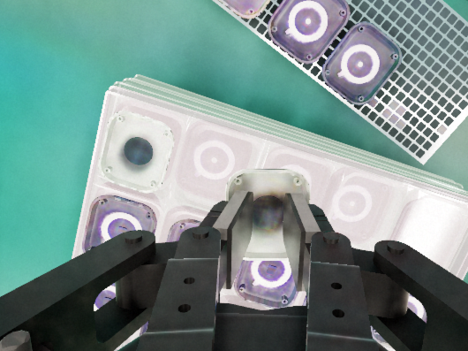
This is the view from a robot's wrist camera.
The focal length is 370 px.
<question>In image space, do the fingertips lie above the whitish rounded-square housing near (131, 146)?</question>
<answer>no</answer>
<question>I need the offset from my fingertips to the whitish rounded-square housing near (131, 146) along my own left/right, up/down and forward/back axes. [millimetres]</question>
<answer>75 mm left / 17 mm up / 54 mm forward</answer>
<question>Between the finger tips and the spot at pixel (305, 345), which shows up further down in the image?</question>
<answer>the spot at pixel (305, 345)</answer>
